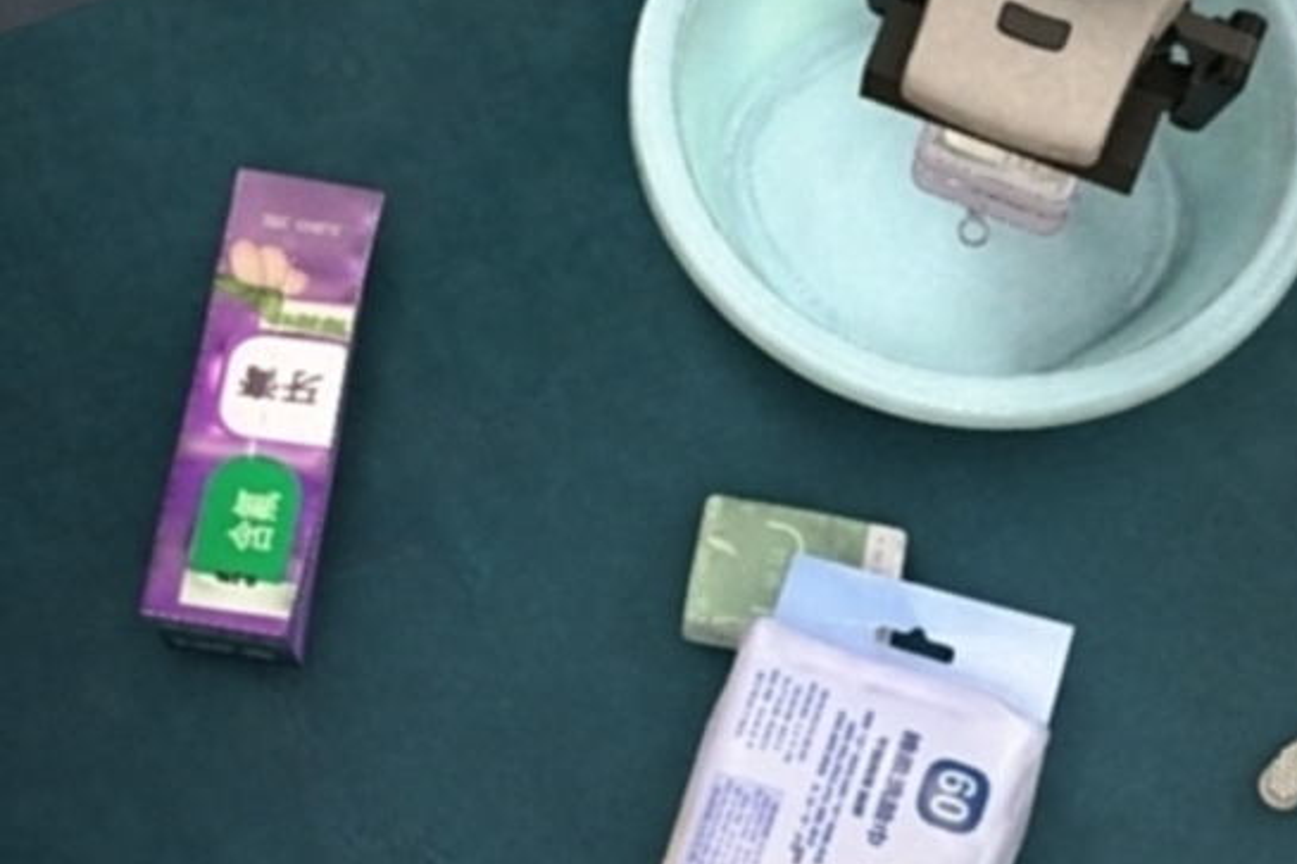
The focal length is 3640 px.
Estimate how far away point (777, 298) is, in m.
1.301
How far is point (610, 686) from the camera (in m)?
1.329
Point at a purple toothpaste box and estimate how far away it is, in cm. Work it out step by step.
Location: (258, 579)
Endpoints: (217, 656), (301, 178)
Size in pixels = sqrt((301 - 217)**2 + (656 - 178)**2) = 485 px
Actual size ~ 18.5 cm
Distance from the camera = focal length * actual size / size in pixels = 3640 * 18.5 / 485 = 138.8 cm
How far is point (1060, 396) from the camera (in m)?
1.294
